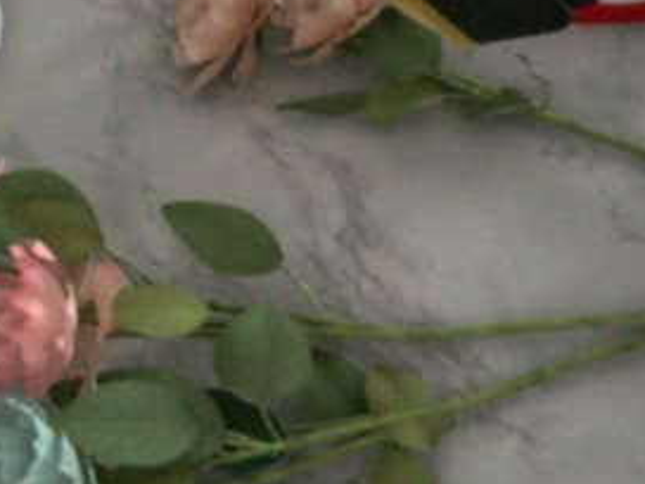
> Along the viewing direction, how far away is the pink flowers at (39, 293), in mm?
491 mm.
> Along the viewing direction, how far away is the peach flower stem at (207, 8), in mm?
603 mm.
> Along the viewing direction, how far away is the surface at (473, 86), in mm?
610 mm.
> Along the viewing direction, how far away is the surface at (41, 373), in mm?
492 mm.
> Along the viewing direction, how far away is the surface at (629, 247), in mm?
569 mm.
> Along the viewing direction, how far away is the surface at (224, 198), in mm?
604 mm.
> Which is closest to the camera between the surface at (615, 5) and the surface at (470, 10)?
The surface at (470, 10).
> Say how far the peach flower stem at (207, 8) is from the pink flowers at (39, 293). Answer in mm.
177 mm.
